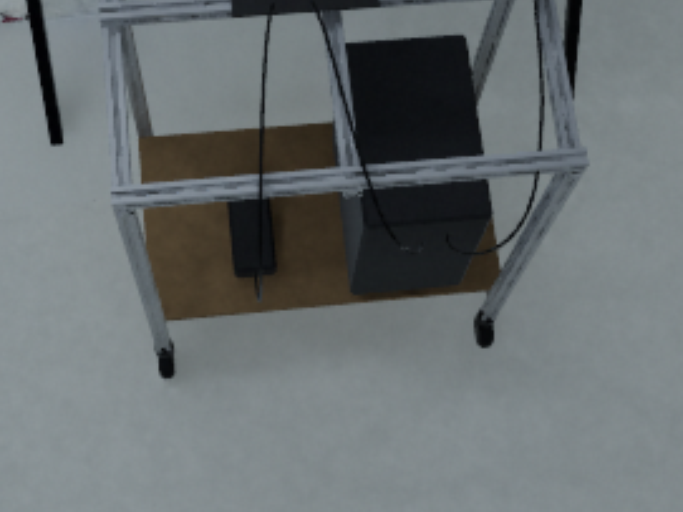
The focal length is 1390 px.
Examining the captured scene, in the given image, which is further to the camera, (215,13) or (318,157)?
(318,157)

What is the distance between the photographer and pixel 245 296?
6.440ft

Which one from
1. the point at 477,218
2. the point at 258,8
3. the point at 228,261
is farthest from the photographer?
the point at 228,261

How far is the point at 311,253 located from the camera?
198.7 cm

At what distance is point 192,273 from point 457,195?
0.451 m

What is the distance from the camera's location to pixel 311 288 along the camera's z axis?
1971 millimetres

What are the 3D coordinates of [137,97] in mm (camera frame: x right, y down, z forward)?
(-280, -218, 1914)

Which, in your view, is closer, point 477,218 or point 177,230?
point 477,218

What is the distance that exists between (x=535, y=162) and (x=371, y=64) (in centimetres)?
36.2

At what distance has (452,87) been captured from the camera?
174.7 centimetres

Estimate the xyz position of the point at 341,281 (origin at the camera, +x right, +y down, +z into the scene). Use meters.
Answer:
(0.000, 0.036, 1.977)

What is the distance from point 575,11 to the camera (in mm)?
2165

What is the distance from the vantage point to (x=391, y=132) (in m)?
1.724

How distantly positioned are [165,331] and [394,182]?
578mm

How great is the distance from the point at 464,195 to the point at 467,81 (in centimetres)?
15.2

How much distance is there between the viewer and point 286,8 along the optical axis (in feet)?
4.906

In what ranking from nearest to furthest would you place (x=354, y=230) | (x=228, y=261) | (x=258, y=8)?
(x=258, y=8), (x=354, y=230), (x=228, y=261)

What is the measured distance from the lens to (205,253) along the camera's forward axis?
1.979 m

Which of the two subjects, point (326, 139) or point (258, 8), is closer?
point (258, 8)

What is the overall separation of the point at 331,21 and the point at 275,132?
0.524 meters

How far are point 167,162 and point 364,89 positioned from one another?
401 millimetres

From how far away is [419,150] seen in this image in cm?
171.9

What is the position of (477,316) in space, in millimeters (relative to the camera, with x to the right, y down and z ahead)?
(204, 91, 2082)
